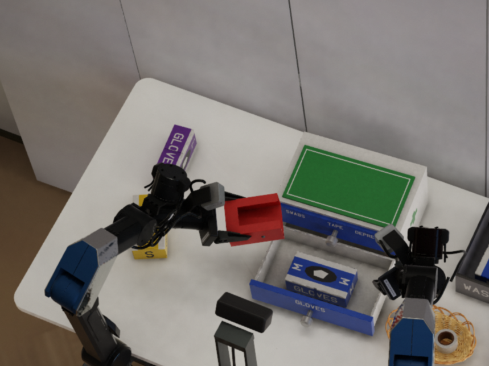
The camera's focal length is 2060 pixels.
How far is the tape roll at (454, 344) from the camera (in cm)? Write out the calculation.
Physical size ≈ 4.9 cm
Opposite edges: (446, 329), (446, 354)
Size in the image = 354 − 329 = 25 px
Depth = focal length × physical size / size in the image = 2060 × 4.9 / 25 = 403.8 cm
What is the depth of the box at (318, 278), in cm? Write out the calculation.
Physical size ≈ 13.4 cm
Opposite edges: (289, 269), (353, 289)
Size in the image = √((353 − 289)² + (289 − 269)²) = 67 px
Depth = focal length × physical size / size in the image = 2060 × 13.4 / 67 = 412.0 cm
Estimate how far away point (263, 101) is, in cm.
428.3
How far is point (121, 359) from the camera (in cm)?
400.9
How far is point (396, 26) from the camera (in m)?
3.797
